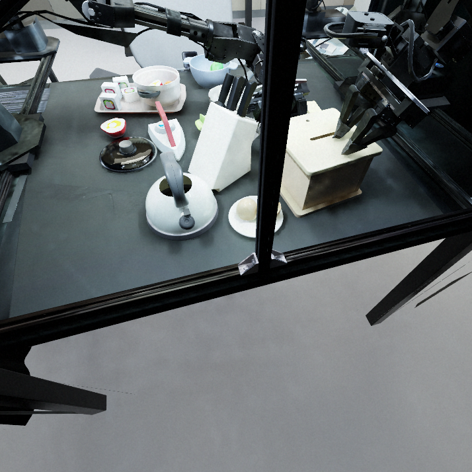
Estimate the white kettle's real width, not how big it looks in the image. ~12.0 centimeters
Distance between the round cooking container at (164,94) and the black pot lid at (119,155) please ~22.4 centimeters
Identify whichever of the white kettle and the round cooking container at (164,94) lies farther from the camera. The round cooking container
